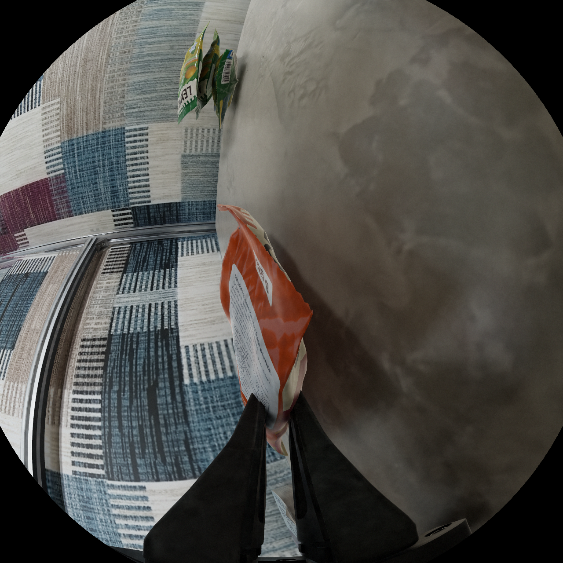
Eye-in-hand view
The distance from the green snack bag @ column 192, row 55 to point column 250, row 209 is 26.7 centimeters.
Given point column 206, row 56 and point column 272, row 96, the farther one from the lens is point column 206, row 56.
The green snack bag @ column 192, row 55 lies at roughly 16.8 centimeters from the camera.
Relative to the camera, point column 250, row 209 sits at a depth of 20.9 centimeters.
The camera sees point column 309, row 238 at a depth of 11.1 centimeters.
